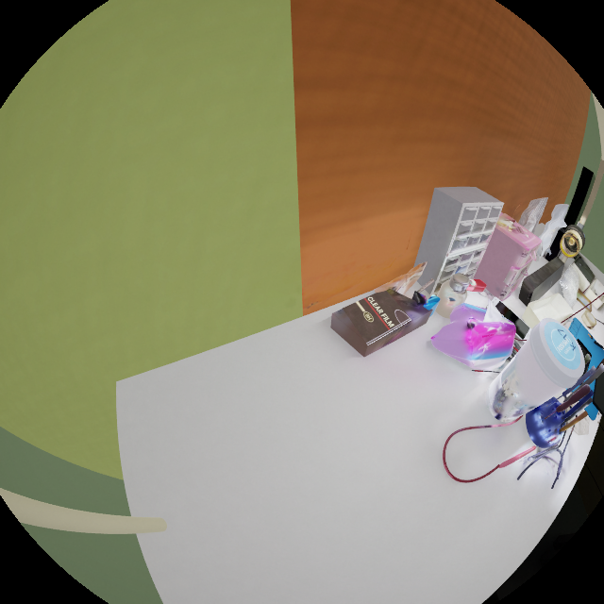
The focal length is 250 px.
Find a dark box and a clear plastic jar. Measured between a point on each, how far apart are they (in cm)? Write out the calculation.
Dark box: pixel (395, 319), depth ≈ 40.7 cm
Clear plastic jar: pixel (502, 397), depth ≈ 27.6 cm
Offset in the image plane ≈ 19.2 cm
Depth offset = 40.7 − 27.6 = 13.1 cm
Straight-line distance = √(offset in the image plane² + depth offset²) = √(19.2² + 13.1²) = 23.2 cm
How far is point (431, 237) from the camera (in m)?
0.45
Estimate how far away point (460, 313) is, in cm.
37.4
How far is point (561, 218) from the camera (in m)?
0.49
